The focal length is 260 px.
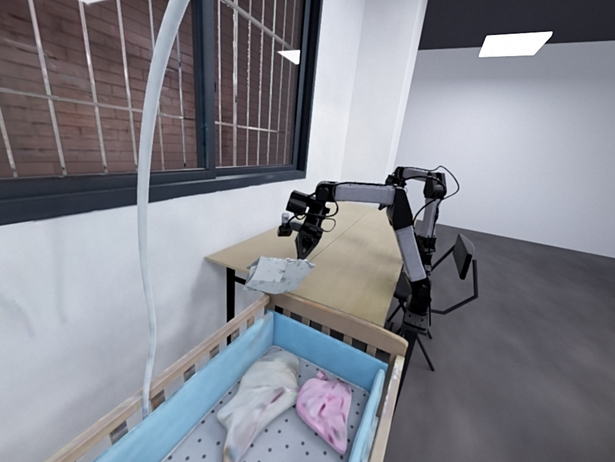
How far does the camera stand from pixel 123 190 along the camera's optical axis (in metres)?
0.814

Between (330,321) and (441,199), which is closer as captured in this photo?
(330,321)

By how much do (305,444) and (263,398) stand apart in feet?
0.525

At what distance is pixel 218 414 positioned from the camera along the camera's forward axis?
2.274ft

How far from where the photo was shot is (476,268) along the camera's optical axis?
1338 millimetres

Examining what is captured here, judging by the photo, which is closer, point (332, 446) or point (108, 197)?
point (332, 446)

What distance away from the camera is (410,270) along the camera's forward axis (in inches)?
33.92

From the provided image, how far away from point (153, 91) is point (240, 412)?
2.519 ft

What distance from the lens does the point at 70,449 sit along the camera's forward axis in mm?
473

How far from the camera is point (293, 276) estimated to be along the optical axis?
78.2 cm

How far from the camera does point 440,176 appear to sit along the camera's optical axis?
4.224 feet

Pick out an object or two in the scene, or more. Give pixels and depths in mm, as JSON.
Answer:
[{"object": "folded white patterned cloth", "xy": [277, 270], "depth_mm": 735}, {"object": "wooden crib", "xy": [351, 324], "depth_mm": 861}, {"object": "pink baby garment", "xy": [314, 408], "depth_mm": 734}, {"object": "chair", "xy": [462, 250], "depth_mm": 1487}, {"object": "cream cloth", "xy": [257, 390], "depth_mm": 768}, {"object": "blue crib bumper", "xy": [225, 364], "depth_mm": 762}]

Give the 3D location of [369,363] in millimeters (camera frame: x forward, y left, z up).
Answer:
(829, -199, -426)

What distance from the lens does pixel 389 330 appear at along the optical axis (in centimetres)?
168.9

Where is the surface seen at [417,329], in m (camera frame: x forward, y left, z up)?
(0.846, -0.362, -0.323)

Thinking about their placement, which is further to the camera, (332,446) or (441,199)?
(441,199)

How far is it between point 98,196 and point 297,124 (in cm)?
136.4

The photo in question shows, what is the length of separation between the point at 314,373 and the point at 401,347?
31.8 cm
